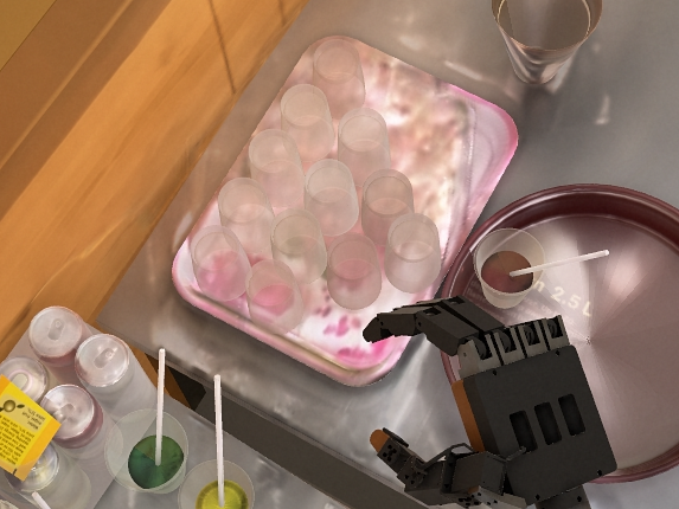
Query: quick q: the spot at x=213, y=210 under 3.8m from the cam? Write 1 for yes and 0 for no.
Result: 1
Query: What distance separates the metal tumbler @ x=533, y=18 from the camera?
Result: 1.5m
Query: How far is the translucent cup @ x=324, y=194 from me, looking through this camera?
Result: 1.4m
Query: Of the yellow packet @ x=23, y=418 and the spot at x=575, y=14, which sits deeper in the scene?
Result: The spot at x=575, y=14
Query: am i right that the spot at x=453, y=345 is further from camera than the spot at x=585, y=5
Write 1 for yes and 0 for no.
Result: 0
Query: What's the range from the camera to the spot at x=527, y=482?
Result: 1.2m
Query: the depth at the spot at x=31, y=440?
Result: 1.3m
